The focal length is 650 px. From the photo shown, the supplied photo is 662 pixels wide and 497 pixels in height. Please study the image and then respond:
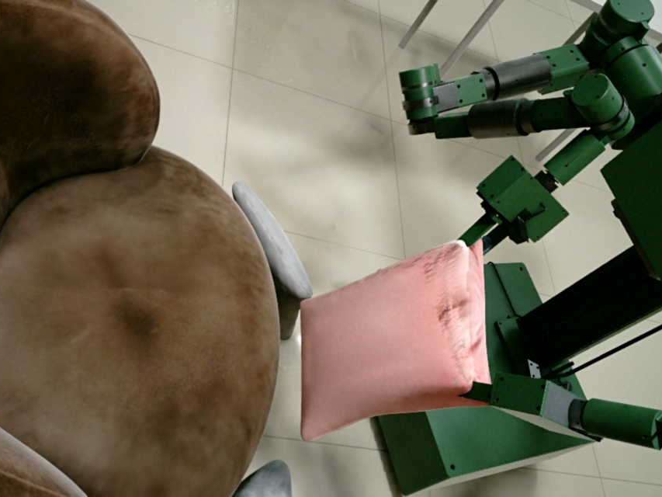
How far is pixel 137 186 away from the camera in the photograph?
1230 millimetres

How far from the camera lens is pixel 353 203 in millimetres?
2037

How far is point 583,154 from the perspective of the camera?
953 mm

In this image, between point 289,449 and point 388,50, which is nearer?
point 289,449

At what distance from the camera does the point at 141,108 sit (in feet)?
3.79

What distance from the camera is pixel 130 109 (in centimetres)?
114.1

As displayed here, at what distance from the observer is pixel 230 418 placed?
3.481 feet

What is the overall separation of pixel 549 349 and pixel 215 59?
1.35 m

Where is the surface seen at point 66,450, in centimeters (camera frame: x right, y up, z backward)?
(-38.8, -29.7, -93.9)

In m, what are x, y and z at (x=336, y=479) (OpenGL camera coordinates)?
(0.013, -0.550, -1.540)

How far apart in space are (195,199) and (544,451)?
100.3 cm

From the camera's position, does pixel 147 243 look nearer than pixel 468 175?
Yes

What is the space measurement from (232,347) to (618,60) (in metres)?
0.85

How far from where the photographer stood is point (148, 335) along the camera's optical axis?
1066 mm

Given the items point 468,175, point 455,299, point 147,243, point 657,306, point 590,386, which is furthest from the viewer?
point 468,175

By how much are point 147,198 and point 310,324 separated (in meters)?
0.39

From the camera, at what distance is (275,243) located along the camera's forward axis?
133.9cm

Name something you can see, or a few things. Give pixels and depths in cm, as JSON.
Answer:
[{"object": "pink pillow", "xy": [376, 352], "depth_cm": 100.9}]
